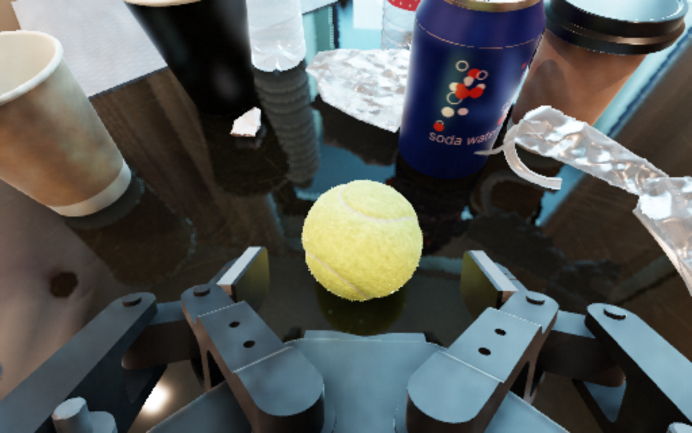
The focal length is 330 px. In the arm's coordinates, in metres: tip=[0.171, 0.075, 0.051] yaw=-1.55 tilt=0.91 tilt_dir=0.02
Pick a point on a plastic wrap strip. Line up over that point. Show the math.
Plastic wrap strip: pixel (583, 142)
Spot straight below the gripper: (362, 294)
Offset right in the picture ≈ 0.114 m
Offset up in the picture ≈ 0.068 m
Picture right, in the arm's axes = (cos(yaw), sin(yaw)) = (cos(-1.55), sin(-1.55)) = (0.021, -1.000)
Picture up, in the arm's axes = (-sin(yaw), cos(yaw)) = (1.000, 0.021)
Move = offset right × picture right + offset up × picture up = 0.114 × (0.021, -1.000) + 0.068 × (1.000, 0.021) = (0.070, -0.113) m
New position = tip + move = (0.171, 0.075) + (0.070, -0.113) = (0.241, -0.038) m
Distance to move = √(0.070² + (-0.113)²) = 0.133 m
Lined up before moving (within 0.02 m)? 0.133 ≥ 0.02, so no
